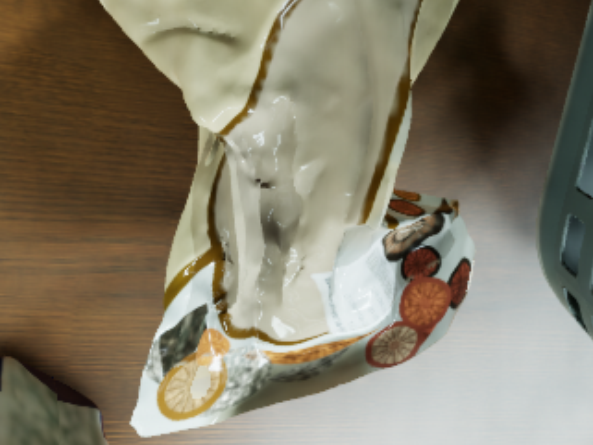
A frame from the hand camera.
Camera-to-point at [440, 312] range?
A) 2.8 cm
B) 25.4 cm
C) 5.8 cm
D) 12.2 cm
B
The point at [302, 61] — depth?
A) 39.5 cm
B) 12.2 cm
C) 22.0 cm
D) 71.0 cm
C
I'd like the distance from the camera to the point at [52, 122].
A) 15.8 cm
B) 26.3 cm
B
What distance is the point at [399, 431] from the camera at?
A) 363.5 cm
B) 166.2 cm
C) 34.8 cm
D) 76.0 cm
C
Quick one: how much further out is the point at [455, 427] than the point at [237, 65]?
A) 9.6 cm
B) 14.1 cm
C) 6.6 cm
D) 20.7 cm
B
